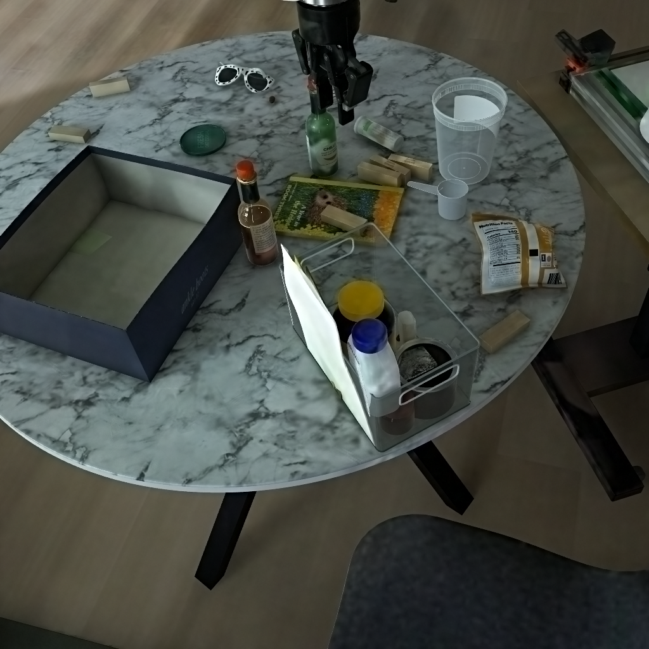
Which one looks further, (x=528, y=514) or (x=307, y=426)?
(x=528, y=514)

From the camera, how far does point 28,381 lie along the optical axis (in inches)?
41.97

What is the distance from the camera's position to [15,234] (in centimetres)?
111.3

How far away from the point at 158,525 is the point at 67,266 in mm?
753

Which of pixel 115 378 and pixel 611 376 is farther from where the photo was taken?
pixel 611 376

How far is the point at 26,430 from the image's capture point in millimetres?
1015

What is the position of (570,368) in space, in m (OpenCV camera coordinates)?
(0.574, 0.103, 1.772)

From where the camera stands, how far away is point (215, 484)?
941mm

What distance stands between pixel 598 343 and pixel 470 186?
754 millimetres

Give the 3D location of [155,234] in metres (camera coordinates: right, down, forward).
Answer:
(-0.273, -0.146, 1.230)

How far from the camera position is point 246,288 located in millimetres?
1142

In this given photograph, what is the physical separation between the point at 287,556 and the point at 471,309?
0.826 m

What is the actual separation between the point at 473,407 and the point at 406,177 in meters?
0.440

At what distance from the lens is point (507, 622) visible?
109.9 centimetres

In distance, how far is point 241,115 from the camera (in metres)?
1.416

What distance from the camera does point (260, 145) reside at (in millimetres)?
1355

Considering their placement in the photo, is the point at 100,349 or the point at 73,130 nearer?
the point at 100,349
